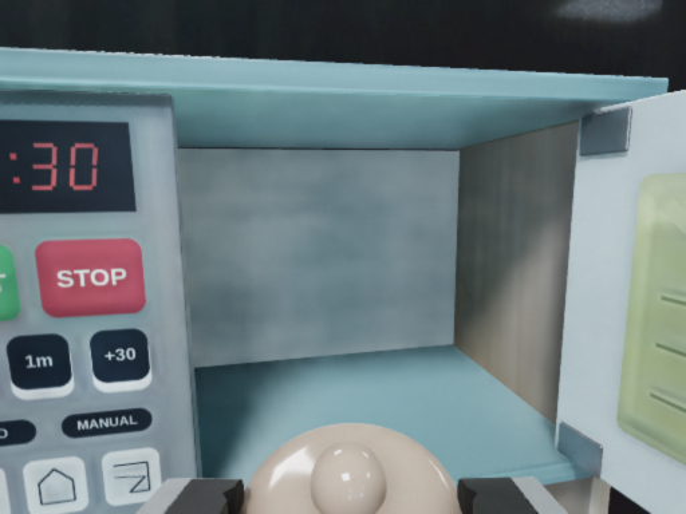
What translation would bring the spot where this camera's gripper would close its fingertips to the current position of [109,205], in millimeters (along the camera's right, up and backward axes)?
(-66, 66, -27)

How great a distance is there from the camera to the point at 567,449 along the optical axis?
0.15 m

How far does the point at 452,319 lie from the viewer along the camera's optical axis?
0.26 metres

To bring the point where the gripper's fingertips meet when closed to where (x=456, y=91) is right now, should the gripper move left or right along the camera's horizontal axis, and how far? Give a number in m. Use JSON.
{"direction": "right", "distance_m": 0.032}

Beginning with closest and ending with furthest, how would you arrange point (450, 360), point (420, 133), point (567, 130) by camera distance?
point (567, 130) < point (420, 133) < point (450, 360)

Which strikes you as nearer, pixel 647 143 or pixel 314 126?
pixel 647 143

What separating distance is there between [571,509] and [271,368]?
0.524 feet

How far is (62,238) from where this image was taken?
0.11 m

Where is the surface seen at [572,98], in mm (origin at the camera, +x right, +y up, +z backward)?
(73, 51, -126)

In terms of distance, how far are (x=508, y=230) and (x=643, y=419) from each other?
102mm

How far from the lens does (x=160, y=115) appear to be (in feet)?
0.35

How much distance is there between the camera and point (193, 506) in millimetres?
69

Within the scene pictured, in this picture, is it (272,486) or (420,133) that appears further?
(420,133)

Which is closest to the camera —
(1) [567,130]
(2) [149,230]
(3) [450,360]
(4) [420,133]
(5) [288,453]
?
(5) [288,453]

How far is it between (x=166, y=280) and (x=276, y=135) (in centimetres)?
9.7

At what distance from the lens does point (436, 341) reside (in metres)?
0.26

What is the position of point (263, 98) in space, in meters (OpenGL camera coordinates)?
(-0.023, 0.047, -0.116)

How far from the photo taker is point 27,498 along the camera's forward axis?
11.6 cm

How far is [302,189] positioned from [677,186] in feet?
0.56

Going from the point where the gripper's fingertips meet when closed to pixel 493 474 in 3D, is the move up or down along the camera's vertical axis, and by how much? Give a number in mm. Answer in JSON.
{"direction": "down", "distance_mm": 28}

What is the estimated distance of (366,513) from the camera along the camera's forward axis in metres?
0.07

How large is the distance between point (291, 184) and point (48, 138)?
0.14m

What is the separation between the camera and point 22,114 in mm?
102

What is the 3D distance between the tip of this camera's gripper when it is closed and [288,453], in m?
0.02

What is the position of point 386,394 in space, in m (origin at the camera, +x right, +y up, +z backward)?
(0.022, -0.071, -0.203)

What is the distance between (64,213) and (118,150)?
22 millimetres

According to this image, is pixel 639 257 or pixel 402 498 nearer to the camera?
pixel 402 498
